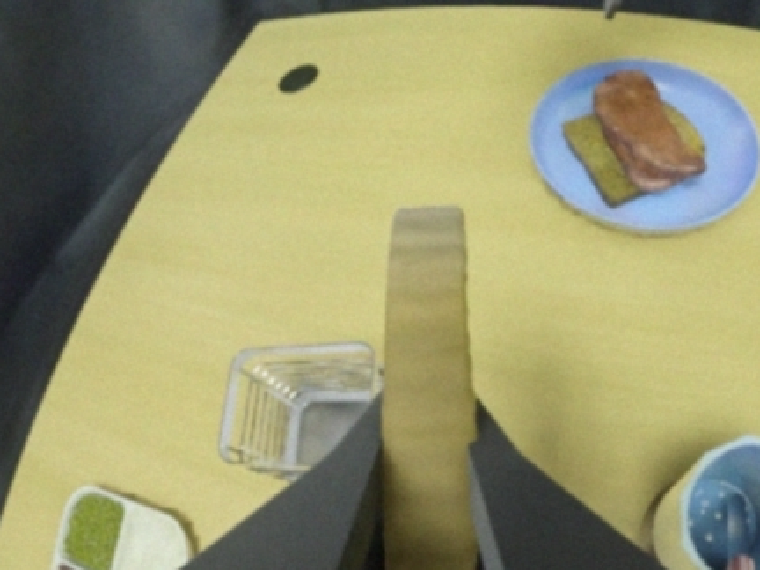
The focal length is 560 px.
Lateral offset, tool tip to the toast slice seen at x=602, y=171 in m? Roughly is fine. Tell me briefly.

Just about 0.15 m to the right.

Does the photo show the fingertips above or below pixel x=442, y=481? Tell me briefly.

The fingertips appear above pixel x=442, y=481 in the photo.

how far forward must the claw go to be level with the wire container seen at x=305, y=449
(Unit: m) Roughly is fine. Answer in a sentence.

I'd say 0.22 m.

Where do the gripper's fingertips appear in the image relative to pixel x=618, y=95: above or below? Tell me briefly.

In the image, the gripper's fingertips are below pixel x=618, y=95.

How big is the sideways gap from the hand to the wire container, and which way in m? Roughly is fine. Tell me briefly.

0.10 m to the left, roughly.

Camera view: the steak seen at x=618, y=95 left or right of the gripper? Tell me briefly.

Hmm, right.

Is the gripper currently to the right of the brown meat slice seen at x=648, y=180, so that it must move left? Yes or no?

No

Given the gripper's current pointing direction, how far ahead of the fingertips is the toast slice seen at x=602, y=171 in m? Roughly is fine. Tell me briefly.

Looks like 0.37 m.

